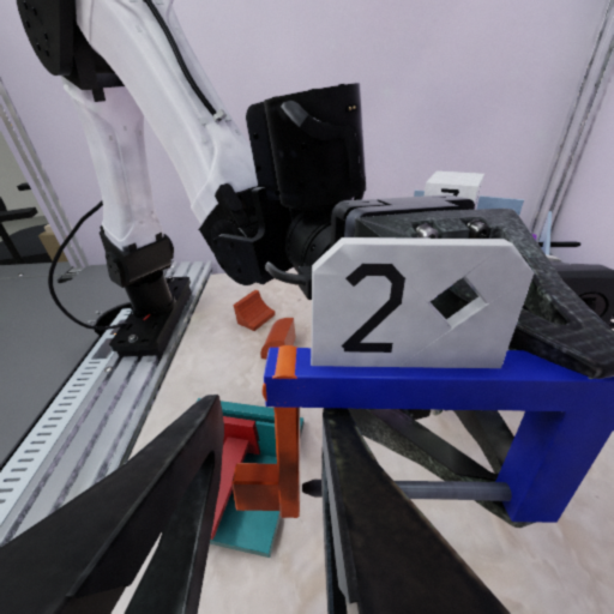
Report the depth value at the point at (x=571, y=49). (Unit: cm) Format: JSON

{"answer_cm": 56.4}

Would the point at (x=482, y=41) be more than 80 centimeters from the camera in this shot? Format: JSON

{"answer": false}

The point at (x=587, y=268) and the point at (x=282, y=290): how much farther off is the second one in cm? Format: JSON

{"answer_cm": 48.6}

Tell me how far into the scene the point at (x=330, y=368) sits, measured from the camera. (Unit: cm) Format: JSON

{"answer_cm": 7.8}

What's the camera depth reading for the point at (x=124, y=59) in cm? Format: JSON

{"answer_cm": 25.1}

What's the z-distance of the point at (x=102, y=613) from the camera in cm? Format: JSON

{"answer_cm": 4.2}

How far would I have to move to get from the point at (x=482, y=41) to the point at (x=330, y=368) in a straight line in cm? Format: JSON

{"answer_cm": 71.9}

